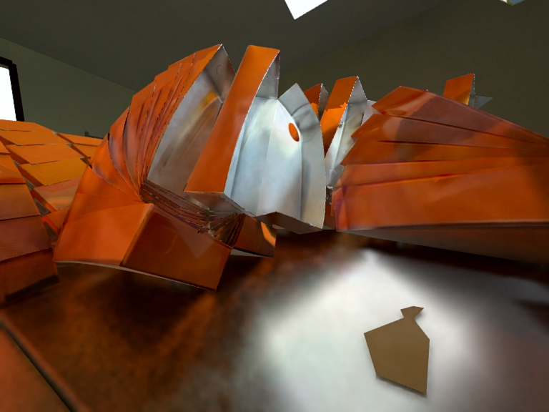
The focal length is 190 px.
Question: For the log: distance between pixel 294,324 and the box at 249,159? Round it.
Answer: roughly 10 inches

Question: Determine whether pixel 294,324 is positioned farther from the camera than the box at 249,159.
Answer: no

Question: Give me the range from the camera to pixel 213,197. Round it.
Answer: roughly 8 inches

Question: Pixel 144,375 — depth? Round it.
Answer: roughly 4 inches

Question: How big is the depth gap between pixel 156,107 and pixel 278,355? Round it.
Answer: roughly 5 inches

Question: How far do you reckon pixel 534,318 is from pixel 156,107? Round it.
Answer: roughly 16 inches

